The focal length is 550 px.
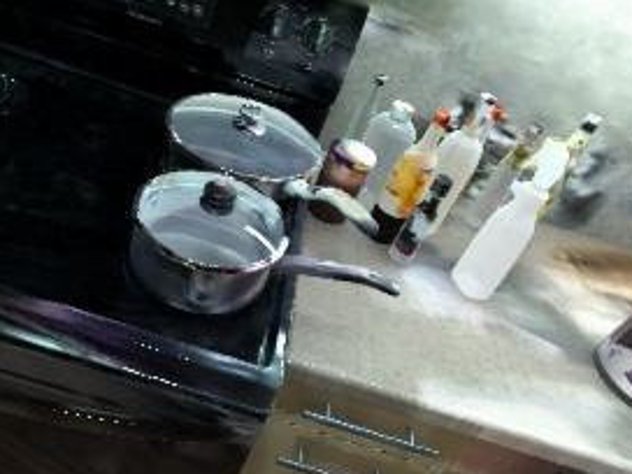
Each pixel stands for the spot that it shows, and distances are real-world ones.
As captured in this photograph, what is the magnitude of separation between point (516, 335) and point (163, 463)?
59.0 centimetres

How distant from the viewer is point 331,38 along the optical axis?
94.8 centimetres

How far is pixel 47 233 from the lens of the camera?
691 millimetres

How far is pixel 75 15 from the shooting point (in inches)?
36.93

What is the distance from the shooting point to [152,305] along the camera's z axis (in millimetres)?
664

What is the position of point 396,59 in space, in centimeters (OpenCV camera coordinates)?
(14.9, -35.6, 109.9)

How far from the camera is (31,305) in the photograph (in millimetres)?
589

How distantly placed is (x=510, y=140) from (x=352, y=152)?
415 millimetres

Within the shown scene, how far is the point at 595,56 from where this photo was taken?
1083 millimetres

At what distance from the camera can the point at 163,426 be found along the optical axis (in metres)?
0.63

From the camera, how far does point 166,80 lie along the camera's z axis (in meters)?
1.01

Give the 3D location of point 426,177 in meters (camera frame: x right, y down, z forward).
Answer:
(0.174, -0.102, 0.939)

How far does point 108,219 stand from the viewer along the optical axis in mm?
752

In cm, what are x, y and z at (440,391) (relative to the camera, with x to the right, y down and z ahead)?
(16.3, 21.0, 80.4)
